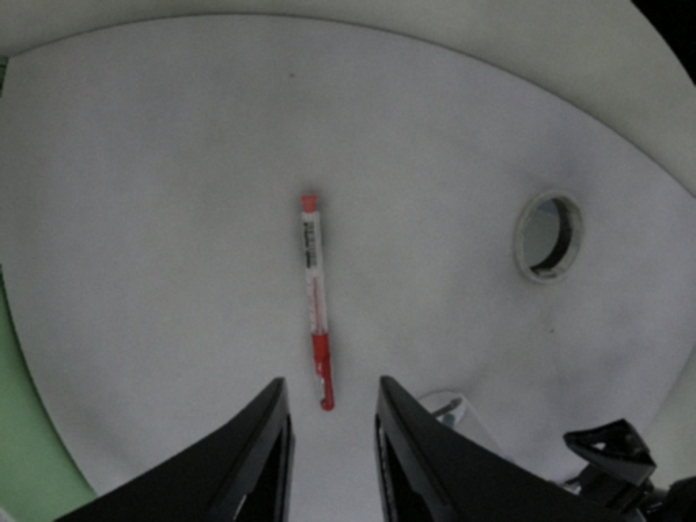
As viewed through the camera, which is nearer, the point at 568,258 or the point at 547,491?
the point at 547,491

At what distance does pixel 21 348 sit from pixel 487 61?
49.0cm

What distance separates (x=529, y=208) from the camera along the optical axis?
6.77 inches

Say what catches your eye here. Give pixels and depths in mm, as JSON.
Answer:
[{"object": "clear red pen", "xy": [309, 237], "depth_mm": 162}, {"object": "beige cable hole grommet", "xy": [572, 250], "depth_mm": 188}]

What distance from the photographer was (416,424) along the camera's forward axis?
0.06m

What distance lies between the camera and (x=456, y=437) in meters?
0.05

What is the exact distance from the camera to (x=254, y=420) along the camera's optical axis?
6.0 cm

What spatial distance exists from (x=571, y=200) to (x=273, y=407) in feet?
0.71

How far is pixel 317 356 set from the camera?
0.605 ft

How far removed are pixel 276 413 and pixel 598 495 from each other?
0.934ft

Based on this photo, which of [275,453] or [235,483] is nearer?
[235,483]

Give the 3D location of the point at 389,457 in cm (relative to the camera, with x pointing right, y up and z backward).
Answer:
(1.2, -5.6, -7.5)

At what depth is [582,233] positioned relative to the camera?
0.18 m

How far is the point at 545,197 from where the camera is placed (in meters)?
0.17

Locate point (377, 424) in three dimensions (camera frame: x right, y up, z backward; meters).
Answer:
(0.009, -0.049, -0.083)

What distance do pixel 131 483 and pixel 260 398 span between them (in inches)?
1.72

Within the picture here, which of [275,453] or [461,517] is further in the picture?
[275,453]

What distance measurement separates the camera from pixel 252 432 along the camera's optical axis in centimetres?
5.5
